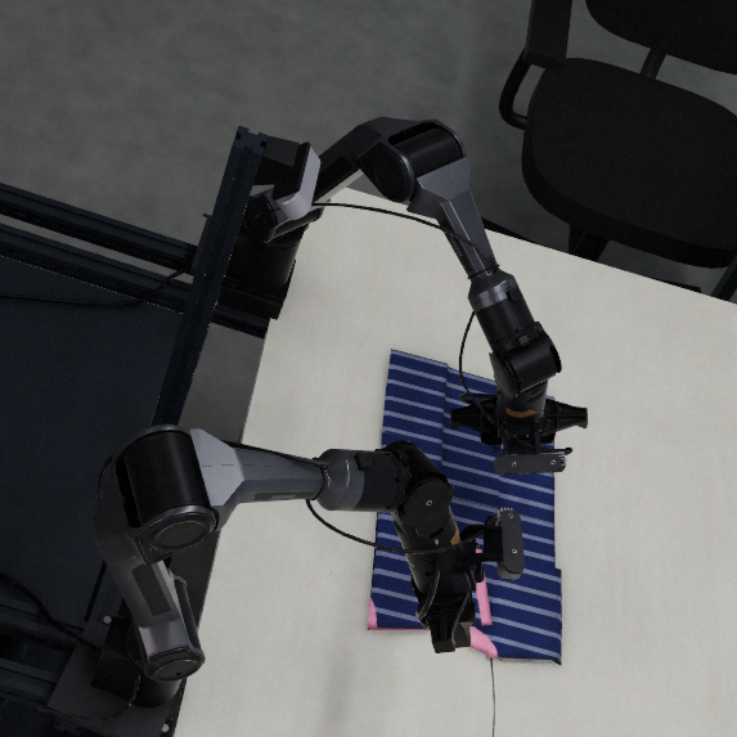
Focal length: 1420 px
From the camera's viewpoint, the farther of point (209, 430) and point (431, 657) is point (209, 430).
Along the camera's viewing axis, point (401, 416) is 1.87 m out.
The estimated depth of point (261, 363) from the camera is 1.87 m.
